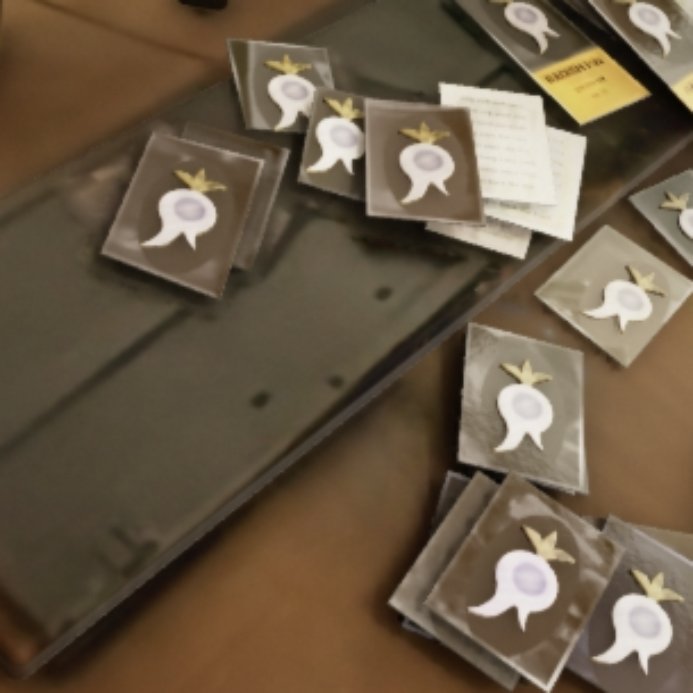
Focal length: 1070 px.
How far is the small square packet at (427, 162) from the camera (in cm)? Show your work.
Real size ≈ 3.9 cm
Opposite edges: (365, 162), (477, 162)
Size in the image = 477 − 365 = 112 px
Depth = focal length × real size / size in the image = 1070 × 3.9 / 112 = 37.3 cm
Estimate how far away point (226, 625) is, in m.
0.303
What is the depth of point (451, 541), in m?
0.318
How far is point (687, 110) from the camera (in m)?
0.442
